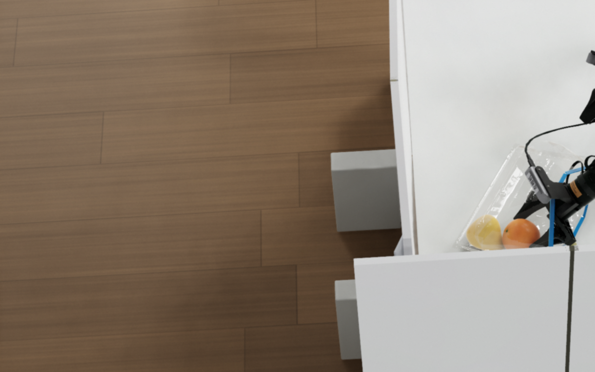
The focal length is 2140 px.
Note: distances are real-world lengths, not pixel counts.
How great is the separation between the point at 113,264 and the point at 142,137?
43.0 centimetres

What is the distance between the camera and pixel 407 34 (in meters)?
4.93

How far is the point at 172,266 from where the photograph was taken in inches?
216.23

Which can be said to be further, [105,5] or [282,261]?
[105,5]

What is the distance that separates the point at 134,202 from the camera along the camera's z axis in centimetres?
563.8

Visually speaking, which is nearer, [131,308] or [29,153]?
[131,308]

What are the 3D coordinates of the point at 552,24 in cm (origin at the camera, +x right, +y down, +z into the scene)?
(58.5, -37.0, 491.9)

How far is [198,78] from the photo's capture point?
19.357ft

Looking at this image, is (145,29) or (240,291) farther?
(145,29)

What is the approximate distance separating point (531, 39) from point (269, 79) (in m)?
1.16

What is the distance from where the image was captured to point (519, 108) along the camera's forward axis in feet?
15.63

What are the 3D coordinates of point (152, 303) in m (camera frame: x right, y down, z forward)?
(-0.366, 0.297, 5.423)

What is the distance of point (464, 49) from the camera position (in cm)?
488.9

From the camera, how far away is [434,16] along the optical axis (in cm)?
496.3

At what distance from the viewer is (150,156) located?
5735mm

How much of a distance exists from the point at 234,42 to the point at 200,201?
57.1cm

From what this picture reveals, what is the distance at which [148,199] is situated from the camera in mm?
5640

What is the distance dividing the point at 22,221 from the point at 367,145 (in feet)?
3.07

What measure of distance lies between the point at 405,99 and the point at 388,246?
39.13 inches

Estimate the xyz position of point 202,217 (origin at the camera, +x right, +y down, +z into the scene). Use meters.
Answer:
(-0.247, 0.082, 5.588)

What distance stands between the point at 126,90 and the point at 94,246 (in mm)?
541
